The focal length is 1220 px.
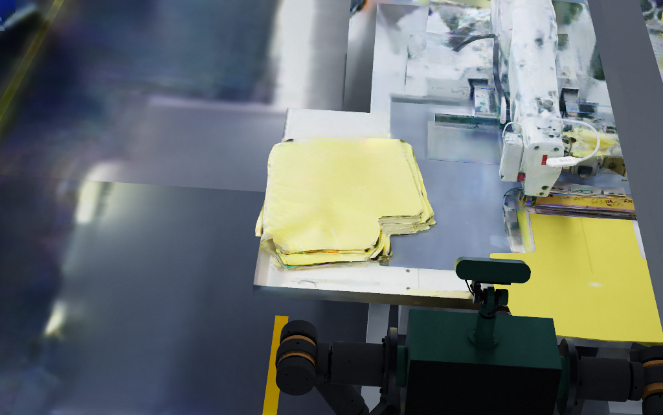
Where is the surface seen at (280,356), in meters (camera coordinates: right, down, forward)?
(-0.110, 0.323, 2.635)

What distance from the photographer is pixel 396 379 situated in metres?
2.616

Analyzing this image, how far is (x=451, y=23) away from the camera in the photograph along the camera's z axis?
4.344m

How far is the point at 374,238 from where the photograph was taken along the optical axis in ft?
11.345

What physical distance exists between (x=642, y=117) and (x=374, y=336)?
96.25 inches

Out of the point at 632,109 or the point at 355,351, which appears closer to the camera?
the point at 632,109

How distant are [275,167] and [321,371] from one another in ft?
3.873

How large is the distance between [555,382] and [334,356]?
471 millimetres

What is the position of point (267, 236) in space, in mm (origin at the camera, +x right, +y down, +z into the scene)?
(-182, 82, 3443)

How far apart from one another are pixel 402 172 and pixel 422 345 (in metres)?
1.197

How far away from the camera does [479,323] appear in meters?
2.565

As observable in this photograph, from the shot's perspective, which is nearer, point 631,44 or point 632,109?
point 632,109

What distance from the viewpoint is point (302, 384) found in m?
2.600

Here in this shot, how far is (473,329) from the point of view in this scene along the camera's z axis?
8.574 feet

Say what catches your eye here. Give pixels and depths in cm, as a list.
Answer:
- white elongated paddle (563, 160): 341.4 cm

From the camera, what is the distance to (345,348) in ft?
8.613

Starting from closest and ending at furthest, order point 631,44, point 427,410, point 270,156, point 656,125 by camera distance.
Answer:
point 656,125 → point 631,44 → point 427,410 → point 270,156

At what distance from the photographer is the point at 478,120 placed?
391.7cm
